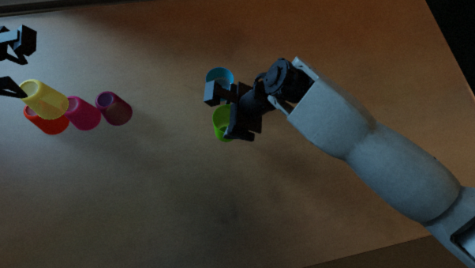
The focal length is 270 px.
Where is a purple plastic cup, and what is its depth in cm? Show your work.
Location: (107, 107)
Edge pixels: (99, 94), (126, 122)
Apparent size = sqrt((126 - 99)^2 + (122 - 94)^2) = 39 px
True size ≈ 10.2 cm
Distance from the camera = focal length * true size / apparent size = 270 * 10.2 / 39 = 70.6 cm
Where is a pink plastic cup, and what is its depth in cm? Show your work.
Location: (91, 117)
Edge pixels: (68, 107), (97, 124)
Apparent size = sqrt((97 - 68)^2 + (124 - 107)^2) = 34 px
True size ≈ 8.7 cm
Distance from the camera = focal length * true size / apparent size = 270 * 8.7 / 34 = 69.1 cm
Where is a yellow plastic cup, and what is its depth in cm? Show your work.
Location: (39, 101)
Edge pixels: (35, 112), (49, 86)
Apparent size = sqrt((49 - 35)^2 + (112 - 86)^2) = 30 px
True size ≈ 7.1 cm
Distance from the camera = focal length * true size / apparent size = 270 * 7.1 / 30 = 63.9 cm
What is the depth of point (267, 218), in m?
0.71
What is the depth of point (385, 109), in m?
0.84
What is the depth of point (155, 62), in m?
0.84
